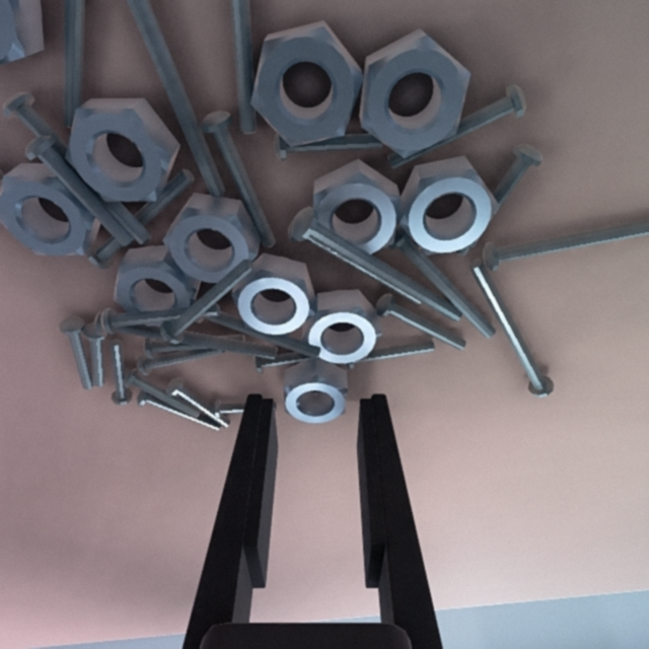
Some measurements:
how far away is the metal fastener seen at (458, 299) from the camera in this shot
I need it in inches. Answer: 4.7 inches.
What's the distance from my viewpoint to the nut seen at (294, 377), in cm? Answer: 13.2 centimetres.
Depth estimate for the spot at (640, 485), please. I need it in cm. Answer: 17.8 centimetres.
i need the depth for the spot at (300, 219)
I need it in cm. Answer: 9.2 centimetres.
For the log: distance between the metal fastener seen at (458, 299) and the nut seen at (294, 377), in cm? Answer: 4.9 centimetres.
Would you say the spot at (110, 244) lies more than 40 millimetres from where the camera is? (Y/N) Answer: Y.
